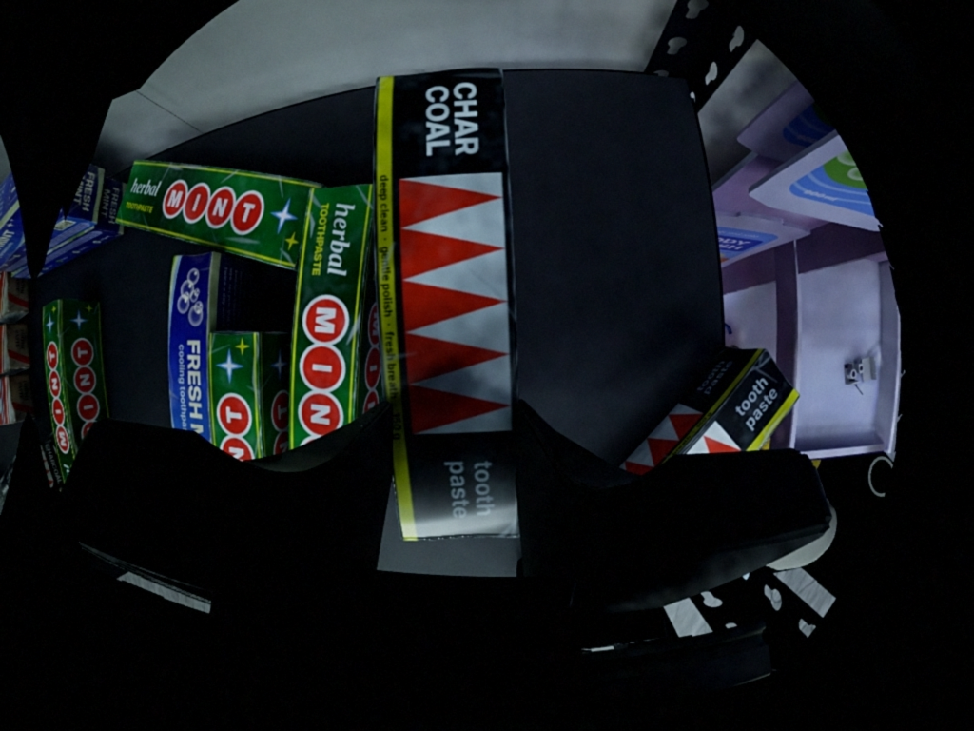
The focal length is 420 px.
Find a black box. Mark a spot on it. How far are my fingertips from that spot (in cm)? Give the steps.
Where the fingertips would meet: at (455, 393), depth ≈ 14.6 cm
Black box: at (438, 471), depth ≈ 14.0 cm
Ahead = object depth - fingertip depth = 14.0 - 14.6 = -0.6 cm
Right of the fingertips ≈ -0.5 cm
Down from the fingertips ≈ 2.6 cm
Distance = √(ahead² + right² + down²) = √((-0.6)² + (-0.5)² + 2.6²) = 2.7 cm
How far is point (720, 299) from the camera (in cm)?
22.4
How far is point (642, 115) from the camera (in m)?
0.219
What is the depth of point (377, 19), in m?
0.181
